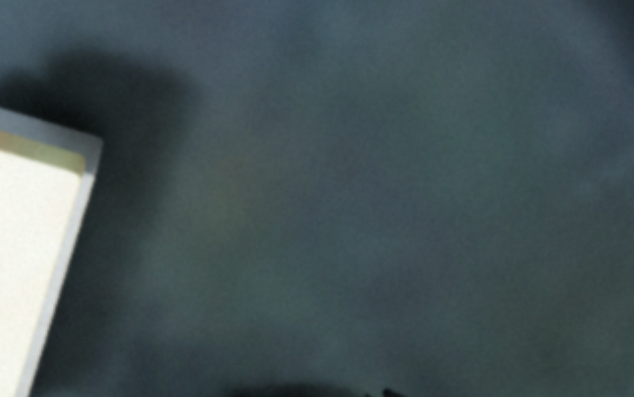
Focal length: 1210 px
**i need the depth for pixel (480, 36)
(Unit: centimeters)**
Looks like 25.1 cm.

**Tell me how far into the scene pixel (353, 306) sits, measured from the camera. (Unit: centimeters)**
That's 27.5 cm.

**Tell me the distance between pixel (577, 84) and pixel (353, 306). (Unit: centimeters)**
They're about 6.9 cm apart.

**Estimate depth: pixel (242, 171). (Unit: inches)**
It's 10.2 in away.

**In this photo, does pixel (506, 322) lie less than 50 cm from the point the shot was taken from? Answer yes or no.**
Yes.

